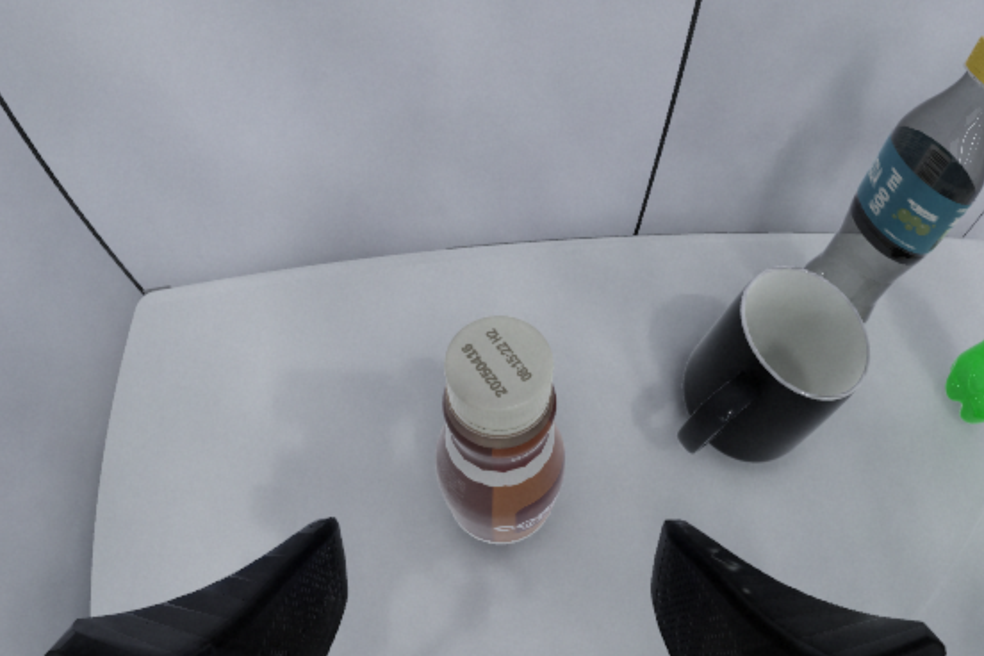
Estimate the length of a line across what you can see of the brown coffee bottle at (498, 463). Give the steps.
Actual span ≈ 5.3 cm
Edges: (434, 463), (565, 463)
Apparent span = 565 - 434 = 131 px
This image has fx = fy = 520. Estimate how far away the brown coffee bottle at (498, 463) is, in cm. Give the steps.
Depth = focal length × actual span / apparent span = 520 × 5.3 / 131 = 21.0 cm
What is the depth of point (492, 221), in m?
0.358
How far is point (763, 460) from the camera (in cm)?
29.0
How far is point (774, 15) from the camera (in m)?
0.220
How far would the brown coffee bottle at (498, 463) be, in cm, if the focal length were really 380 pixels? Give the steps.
Depth = focal length × actual span / apparent span = 380 × 5.3 / 131 = 15.4 cm
